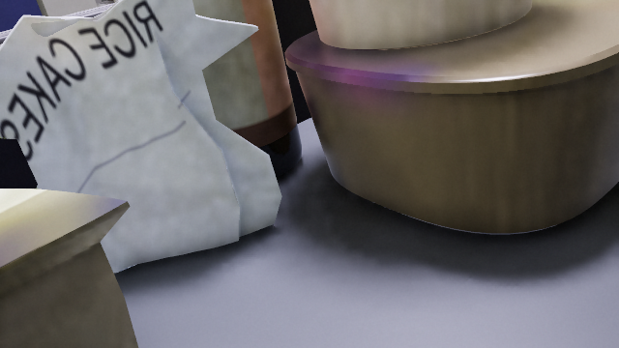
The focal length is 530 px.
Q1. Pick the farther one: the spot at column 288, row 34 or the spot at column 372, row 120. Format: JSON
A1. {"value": "spot at column 288, row 34"}

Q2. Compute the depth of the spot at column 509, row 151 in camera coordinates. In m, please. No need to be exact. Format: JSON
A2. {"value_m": 0.19}

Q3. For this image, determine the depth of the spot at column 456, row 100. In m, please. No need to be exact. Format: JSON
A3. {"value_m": 0.19}

